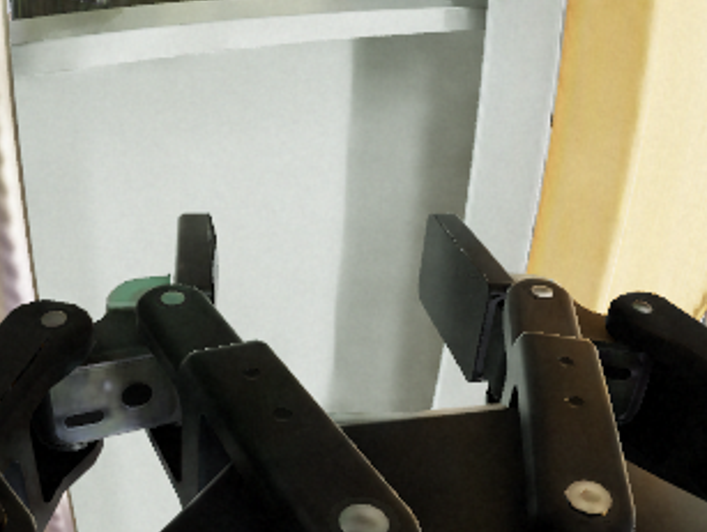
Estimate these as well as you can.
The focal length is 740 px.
Check: point x=153, y=141 nearer than 9in to camera? Write 1 for yes and 0 for no.
Answer: 0
Check: point x=636, y=88 nearer than 5in to camera? Write 1 for yes and 0 for no.
Answer: 0
Check: point x=180, y=109 nearer than 5in to camera? Write 1 for yes and 0 for no.
Answer: 0
Check: point x=641, y=150 nearer than 5.1in to camera? Write 1 for yes and 0 for no.
Answer: 0
Check: point x=339, y=325 nearer than 10in to camera? Write 1 for yes and 0 for no.
Answer: 0
Check: point x=256, y=484 nearer than 5in to camera? Write 1 for yes and 0 for no.
Answer: 1
